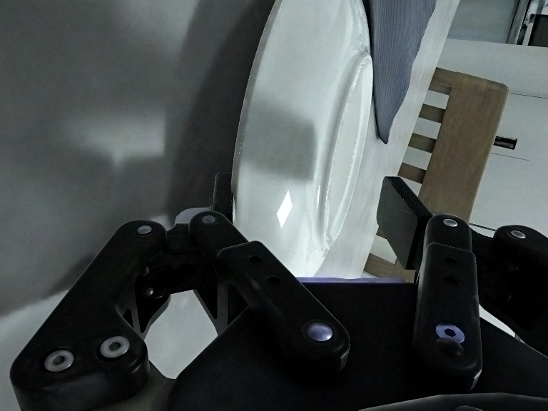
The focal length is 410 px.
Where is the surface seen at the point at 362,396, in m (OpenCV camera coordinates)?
(0.016, 0.035, 0.075)

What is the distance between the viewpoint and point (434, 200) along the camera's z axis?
0.733m

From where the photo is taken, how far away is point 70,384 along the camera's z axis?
7.1cm

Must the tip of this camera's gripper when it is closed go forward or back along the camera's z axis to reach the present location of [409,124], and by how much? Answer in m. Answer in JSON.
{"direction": "forward", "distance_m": 0.468}

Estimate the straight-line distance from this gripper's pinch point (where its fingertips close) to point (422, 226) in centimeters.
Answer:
5.5

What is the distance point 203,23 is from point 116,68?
0.141 ft

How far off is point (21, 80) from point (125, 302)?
0.057 metres

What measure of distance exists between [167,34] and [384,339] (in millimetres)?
110

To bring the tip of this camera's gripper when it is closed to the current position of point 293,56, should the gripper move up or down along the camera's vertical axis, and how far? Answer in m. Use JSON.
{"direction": "up", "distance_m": 0.048}

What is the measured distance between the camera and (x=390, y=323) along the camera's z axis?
9.2 cm

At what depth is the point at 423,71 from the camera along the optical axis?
0.631 metres

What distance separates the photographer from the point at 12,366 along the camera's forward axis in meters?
0.073

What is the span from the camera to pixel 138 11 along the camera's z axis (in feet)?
0.383

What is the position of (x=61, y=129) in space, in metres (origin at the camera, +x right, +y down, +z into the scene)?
(-0.055, -0.020, 0.105)

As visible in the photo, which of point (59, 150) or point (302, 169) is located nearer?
point (59, 150)

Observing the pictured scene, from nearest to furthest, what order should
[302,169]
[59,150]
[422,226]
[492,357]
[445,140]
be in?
[492,357], [59,150], [422,226], [302,169], [445,140]

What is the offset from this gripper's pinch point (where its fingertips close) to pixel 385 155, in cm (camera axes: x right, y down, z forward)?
(13.1, -5.8, 35.7)

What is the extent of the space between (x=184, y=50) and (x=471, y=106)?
2.459 ft

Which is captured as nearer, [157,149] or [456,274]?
[456,274]

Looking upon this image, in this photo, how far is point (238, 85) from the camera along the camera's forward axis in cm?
17.5

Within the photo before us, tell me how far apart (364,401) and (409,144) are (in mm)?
753

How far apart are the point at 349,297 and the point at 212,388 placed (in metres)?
0.040

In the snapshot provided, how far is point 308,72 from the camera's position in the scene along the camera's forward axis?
0.157 metres

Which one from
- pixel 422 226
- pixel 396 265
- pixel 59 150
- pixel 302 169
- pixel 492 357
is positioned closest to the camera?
pixel 492 357

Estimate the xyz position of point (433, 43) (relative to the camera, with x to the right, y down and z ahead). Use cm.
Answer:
(24.9, -25.3, 64.6)

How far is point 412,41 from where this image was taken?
471 millimetres
